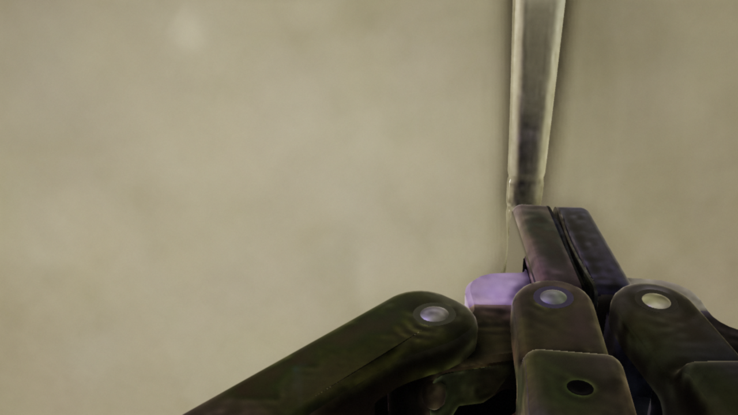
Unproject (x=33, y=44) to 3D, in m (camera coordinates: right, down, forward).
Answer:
(-0.078, -0.038, 0.191)

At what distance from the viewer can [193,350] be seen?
22.3 cm

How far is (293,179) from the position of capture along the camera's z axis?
8.02 inches

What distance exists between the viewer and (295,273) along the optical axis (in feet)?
0.702

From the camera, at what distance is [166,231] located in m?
0.209

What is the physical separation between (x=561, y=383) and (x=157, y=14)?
134 millimetres

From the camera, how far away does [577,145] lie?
0.656 ft

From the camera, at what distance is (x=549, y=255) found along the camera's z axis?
142 millimetres

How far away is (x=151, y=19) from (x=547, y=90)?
0.091 m

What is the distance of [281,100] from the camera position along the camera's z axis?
196mm

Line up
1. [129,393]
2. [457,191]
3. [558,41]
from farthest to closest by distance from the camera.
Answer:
[129,393]
[457,191]
[558,41]

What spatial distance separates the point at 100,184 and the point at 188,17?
0.048 metres

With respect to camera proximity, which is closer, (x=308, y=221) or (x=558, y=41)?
(x=558, y=41)

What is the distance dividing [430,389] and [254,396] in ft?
0.092

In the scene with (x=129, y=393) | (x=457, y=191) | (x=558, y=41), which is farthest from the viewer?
(x=129, y=393)

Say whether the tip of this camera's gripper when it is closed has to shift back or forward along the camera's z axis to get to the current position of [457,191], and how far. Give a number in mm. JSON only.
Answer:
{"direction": "forward", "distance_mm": 36}

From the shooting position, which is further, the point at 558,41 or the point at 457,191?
the point at 457,191

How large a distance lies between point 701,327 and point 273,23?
117 millimetres

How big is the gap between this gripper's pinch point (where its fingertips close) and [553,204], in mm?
40

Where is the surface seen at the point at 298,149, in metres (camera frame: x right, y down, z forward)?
(-0.017, -0.014, 0.201)

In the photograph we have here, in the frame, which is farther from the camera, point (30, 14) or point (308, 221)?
point (308, 221)

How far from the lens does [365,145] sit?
0.200m

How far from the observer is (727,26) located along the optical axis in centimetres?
18.8

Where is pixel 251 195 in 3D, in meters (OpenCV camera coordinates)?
(-0.029, -0.003, 0.205)

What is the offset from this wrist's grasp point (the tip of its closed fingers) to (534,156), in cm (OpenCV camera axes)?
(0.2, -2.0, 2.1)

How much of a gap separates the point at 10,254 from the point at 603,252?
5.93 inches

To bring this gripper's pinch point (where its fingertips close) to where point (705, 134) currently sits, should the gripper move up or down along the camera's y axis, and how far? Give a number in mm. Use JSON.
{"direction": "up", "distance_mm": 26}
